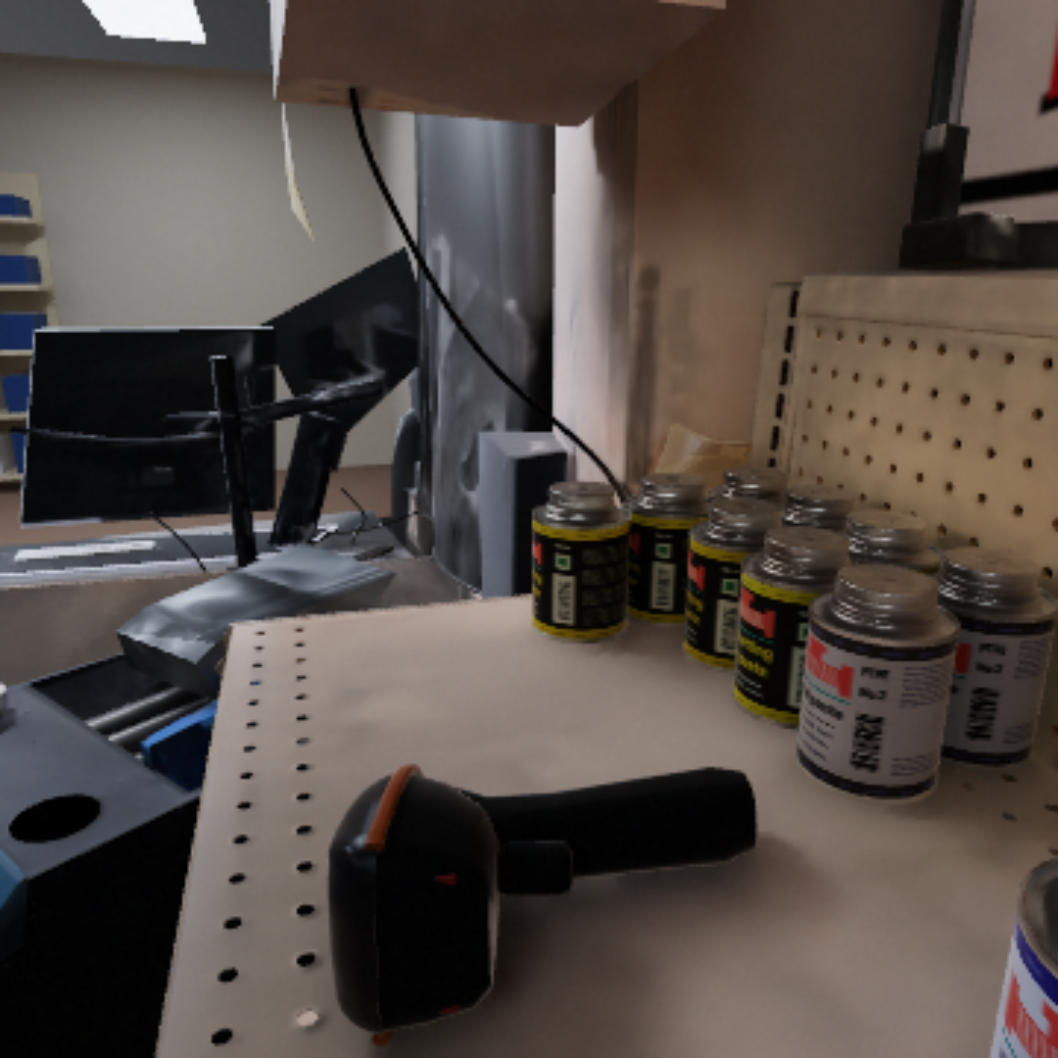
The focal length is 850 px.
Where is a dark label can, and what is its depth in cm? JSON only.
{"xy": [598, 565], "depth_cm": 54.8}
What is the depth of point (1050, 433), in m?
0.427
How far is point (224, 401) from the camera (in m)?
1.592
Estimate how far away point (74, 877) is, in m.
0.870
